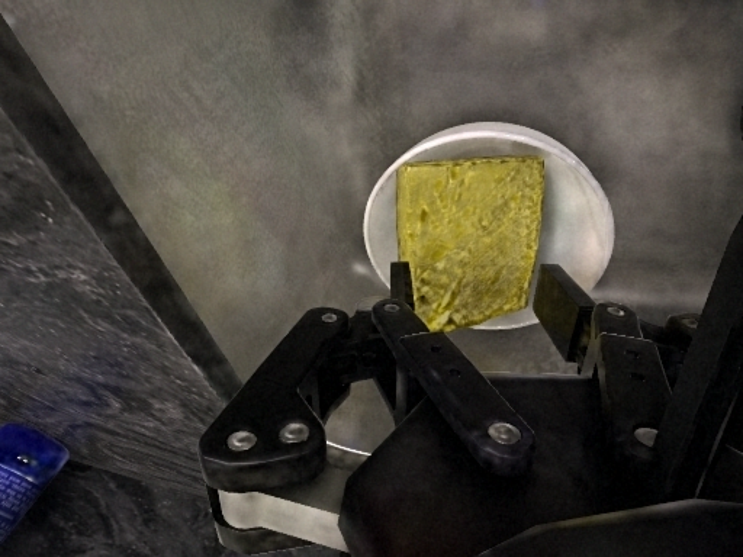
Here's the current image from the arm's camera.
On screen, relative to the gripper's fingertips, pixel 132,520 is lower.
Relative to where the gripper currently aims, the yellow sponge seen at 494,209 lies 17 millimeters to the right and 19 millimeters up.
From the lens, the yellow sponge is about 201 millimeters away.
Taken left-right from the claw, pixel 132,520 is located 236 millimeters to the left.
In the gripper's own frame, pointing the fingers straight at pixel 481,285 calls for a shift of 14 millimeters to the right and 20 millimeters down.
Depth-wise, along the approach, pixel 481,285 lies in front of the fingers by 38 millimeters.
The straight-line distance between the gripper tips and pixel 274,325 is 108 millimeters.
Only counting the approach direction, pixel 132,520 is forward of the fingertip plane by 55 millimeters.
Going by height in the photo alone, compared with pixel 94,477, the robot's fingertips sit higher.
